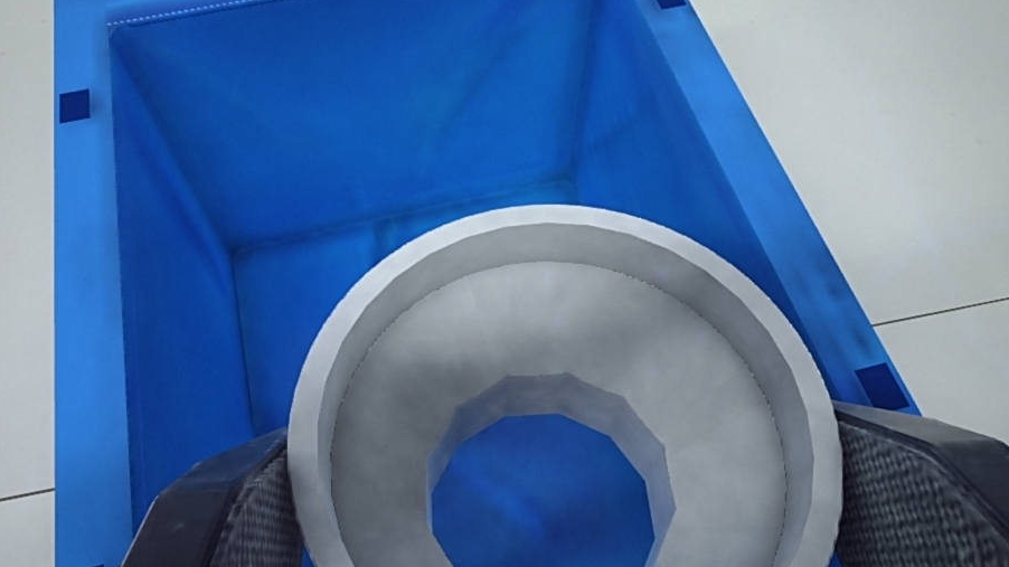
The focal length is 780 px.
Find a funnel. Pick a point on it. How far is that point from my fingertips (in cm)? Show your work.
Where the fingertips would meet: pixel (552, 426), depth: about 10.4 cm
Funnel: pixel (411, 385), depth: about 11.1 cm
Ahead = object depth - fingertip depth = 11.1 - 10.4 = 0.7 cm
Right of the fingertips: about -2.0 cm
Down from the fingertips: about -0.5 cm
Straight-line distance = sqrt(ahead^2 + right^2 + down^2) = sqrt(0.7^2 + (-2.0)^2 + (-0.5)^2) = 2.2 cm
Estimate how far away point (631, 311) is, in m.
0.11
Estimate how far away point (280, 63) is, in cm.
16.6
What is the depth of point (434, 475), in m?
0.12
